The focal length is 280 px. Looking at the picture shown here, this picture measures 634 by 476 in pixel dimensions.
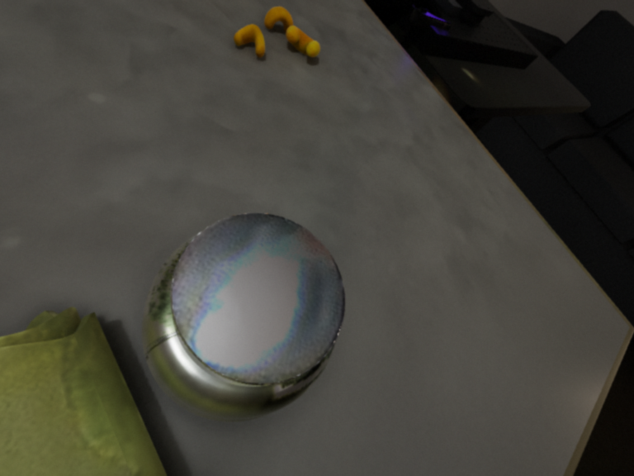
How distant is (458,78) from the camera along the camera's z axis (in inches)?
21.42

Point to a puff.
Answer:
[244,38]

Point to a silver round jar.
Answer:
[282,295]

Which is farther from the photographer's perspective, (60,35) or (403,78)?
(403,78)

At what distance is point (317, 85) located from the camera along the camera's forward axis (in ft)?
0.923

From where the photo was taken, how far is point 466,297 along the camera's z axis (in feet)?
0.734

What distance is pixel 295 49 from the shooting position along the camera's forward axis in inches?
11.66

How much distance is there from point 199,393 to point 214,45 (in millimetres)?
277

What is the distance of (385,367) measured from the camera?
16.9 cm

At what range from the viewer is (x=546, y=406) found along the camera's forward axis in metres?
0.205

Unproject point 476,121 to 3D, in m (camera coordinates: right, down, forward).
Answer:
(0.445, -0.327, 0.792)

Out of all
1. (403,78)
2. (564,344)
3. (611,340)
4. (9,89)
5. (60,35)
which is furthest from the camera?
(403,78)

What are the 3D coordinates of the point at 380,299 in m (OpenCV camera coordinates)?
(0.043, 0.042, 0.191)

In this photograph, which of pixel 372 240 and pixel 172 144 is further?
pixel 372 240

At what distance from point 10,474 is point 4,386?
2.3 cm

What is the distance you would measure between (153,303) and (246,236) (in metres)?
0.040

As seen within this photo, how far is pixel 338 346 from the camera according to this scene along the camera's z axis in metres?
0.163

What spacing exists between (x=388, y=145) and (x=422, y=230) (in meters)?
0.097

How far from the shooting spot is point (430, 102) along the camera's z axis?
364 mm
